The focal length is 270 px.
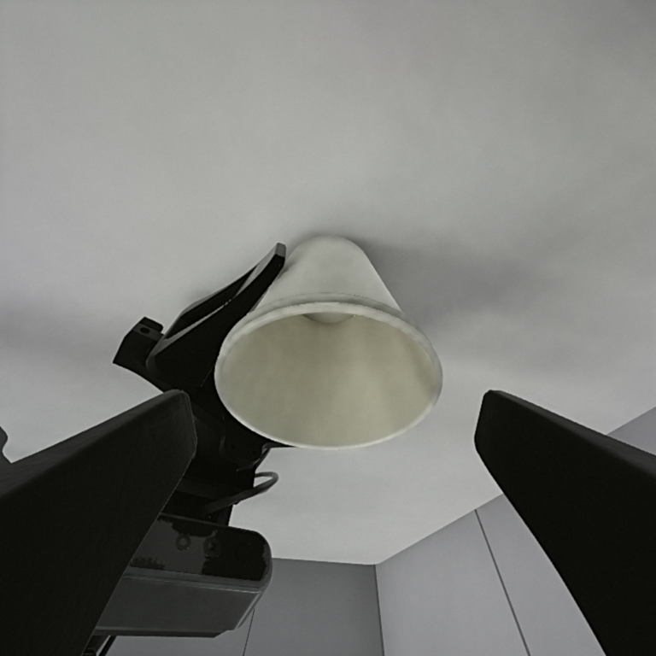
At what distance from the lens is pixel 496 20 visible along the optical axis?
9.6 cm

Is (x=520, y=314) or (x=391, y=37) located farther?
(x=520, y=314)

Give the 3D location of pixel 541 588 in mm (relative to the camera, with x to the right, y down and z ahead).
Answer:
(250, 306, 312)

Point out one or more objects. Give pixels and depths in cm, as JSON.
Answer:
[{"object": "white paper cup", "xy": [269, 363], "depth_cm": 12.6}]

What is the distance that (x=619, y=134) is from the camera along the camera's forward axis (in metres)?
0.117

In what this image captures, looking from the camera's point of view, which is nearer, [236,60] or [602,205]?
[236,60]

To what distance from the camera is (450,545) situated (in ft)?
1.492

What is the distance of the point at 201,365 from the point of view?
0.119 meters

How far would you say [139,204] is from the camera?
13.6 cm

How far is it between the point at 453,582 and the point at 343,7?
65.6 centimetres

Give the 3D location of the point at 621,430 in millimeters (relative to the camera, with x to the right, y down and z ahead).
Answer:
(302, 106, 274)

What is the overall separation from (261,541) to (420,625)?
0.598 meters

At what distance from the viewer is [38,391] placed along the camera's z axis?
23.0cm

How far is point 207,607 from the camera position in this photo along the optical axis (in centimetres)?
9.9

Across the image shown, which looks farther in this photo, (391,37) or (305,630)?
(305,630)

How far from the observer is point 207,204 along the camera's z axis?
0.445ft

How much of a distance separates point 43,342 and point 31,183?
0.121 meters
